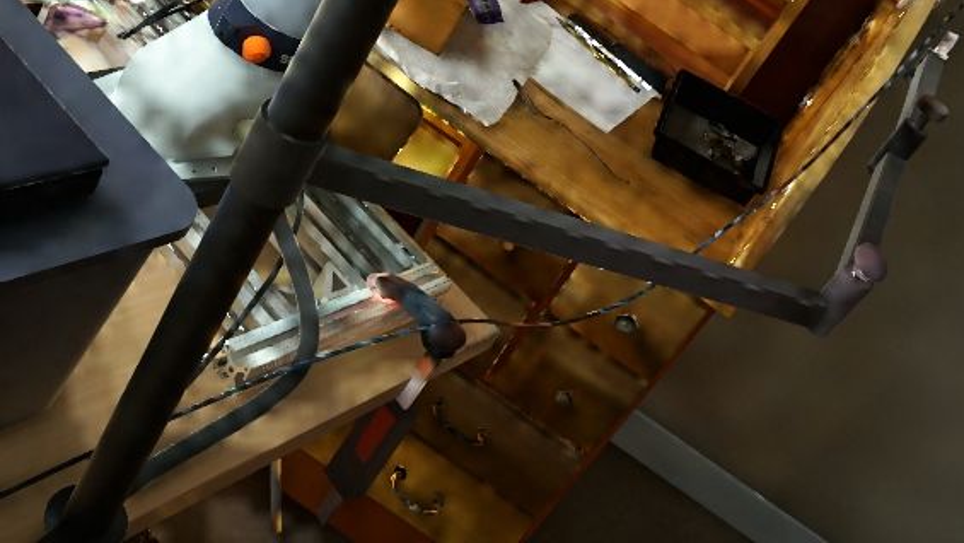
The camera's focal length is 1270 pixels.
Operator: I want to know how far the black tray at (696,96) is from the camera. Tell me briefly.
Robot: The camera sees the black tray at (696,96) at a depth of 6.0ft.
Operator: Tell me the width of the black tray at (696,96) in the real world. Tell me briefly.
Robot: The estimated width of the black tray at (696,96) is 0.6ft.
Operator: What is the direct line distance between the black tray at (696,96) and the white paper at (562,67)? Tell me briefly.
Robot: The straight-line distance between the black tray at (696,96) and the white paper at (562,67) is 0.7ft.
Operator: Give me the depth of the white paper at (562,67). Tell me briefly.
Robot: Along the camera's viewing axis, the white paper at (562,67) is 5.9ft out.
